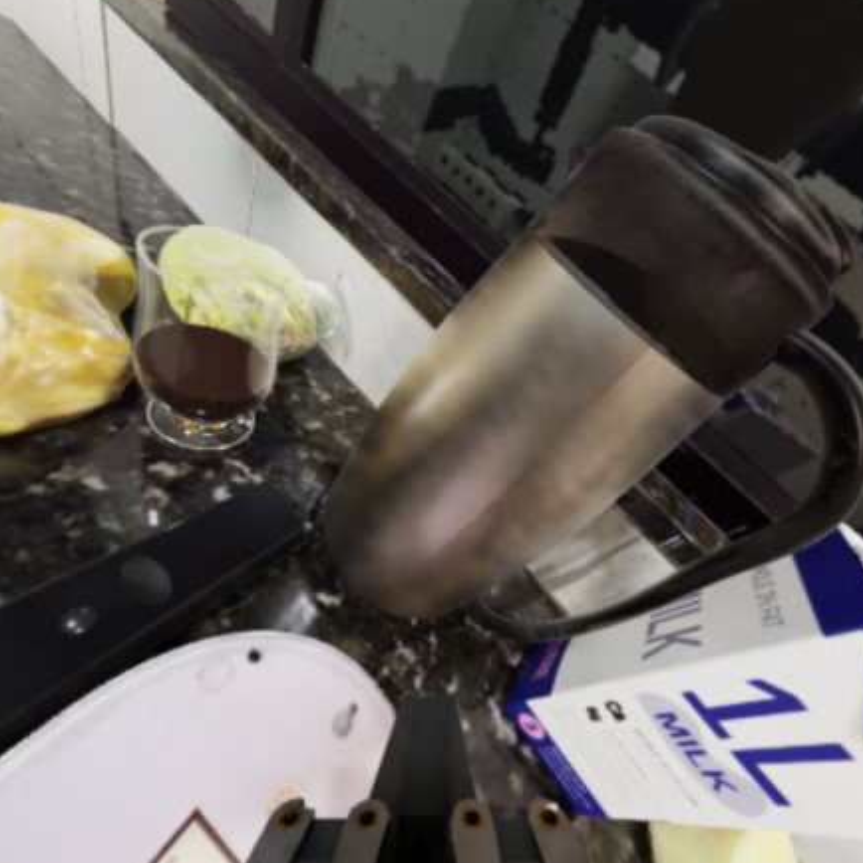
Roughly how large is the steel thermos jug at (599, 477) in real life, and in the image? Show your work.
Actual size ≈ 22.2 cm
Endpoints: (485, 630), (785, 232)
Size in pixels = √((785 − 485)² + (630 − 232)²) = 498 px
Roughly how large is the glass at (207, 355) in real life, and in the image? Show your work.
Actual size ≈ 12.9 cm
Endpoints: (203, 449), (213, 234)
Size in pixels = √((213 − 203)² + (449 − 234)²) = 215 px
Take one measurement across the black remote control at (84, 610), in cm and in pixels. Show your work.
Actual size ≈ 4.7 cm
Endpoints: (59, 574), (124, 667)
Size in pixels = √((124 − 59)² + (667 − 574)²) = 113 px
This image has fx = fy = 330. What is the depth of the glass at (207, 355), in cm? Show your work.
Distance = focal length × actual size / size in pixels = 330 × 12.9 / 215 = 19.8 cm
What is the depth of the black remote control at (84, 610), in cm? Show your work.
Distance = focal length × actual size / size in pixels = 330 × 4.7 / 113 = 13.7 cm
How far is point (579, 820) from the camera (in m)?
0.20
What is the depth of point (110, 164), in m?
0.36
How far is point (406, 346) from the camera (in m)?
0.29
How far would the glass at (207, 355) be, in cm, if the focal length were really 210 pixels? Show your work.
Distance = focal length × actual size / size in pixels = 210 × 12.9 / 215 = 12.6 cm
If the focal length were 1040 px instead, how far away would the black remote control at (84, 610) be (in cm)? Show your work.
Distance = focal length × actual size / size in pixels = 1040 × 4.7 / 113 = 43.3 cm
